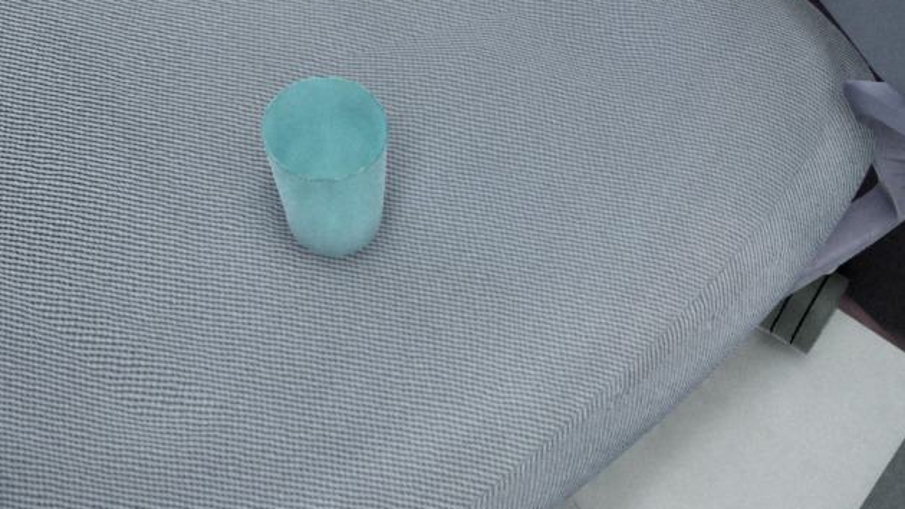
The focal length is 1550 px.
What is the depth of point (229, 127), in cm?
65.6
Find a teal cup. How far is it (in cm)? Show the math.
Location: (345, 161)
Edges: (270, 166), (386, 166)
Apparent size = 386 − 270 = 116 px
Physical size ≈ 4.4 cm
Distance = focal length × physical size ÷ apparent size = 1550 × 4.4 ÷ 116 = 58.8 cm
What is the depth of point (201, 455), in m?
0.582
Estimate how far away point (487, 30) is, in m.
0.704
